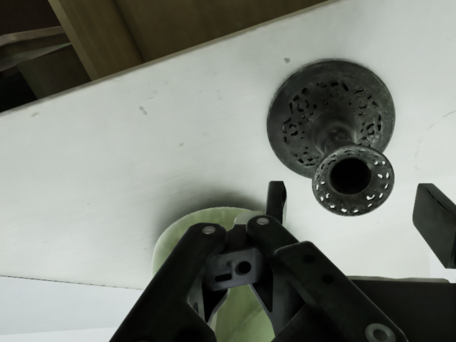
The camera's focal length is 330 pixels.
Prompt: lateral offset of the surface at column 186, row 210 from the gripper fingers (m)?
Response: 0.115 m to the left.

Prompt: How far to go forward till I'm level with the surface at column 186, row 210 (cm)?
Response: About 10.1 cm.

